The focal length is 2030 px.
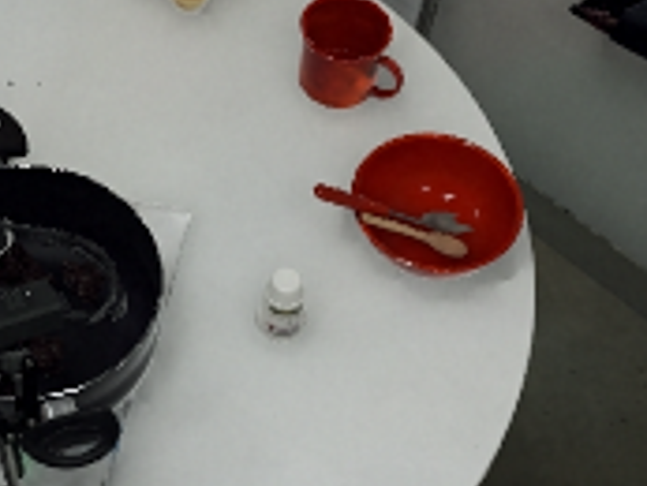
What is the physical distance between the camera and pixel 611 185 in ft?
8.706

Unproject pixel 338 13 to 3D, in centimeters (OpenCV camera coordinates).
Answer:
(1.5, -22.8, 200.5)

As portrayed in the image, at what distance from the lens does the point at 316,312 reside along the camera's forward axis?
73.40 inches

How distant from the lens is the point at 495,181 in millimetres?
1923

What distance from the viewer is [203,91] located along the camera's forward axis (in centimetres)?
200.1

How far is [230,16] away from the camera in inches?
81.16

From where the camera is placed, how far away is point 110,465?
5.709ft

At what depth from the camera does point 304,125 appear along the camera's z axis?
78.36 inches

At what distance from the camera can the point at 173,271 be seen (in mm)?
1868

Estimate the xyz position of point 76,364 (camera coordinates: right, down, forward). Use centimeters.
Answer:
(-21.9, 10.8, 179.6)

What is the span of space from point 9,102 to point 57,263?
0.659 ft

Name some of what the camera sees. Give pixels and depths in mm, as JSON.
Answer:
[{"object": "red cup", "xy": [342, 28], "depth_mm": 2023}, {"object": "red bowl", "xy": [420, 158], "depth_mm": 1939}]
